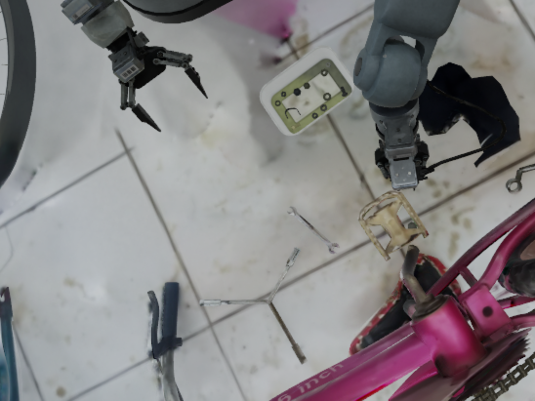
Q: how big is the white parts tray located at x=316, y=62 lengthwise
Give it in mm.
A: 187 millimeters
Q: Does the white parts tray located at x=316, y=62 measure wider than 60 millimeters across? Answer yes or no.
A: Yes
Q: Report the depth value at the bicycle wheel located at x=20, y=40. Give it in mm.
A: 1157 millimeters
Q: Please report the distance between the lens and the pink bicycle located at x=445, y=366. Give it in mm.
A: 543 millimeters
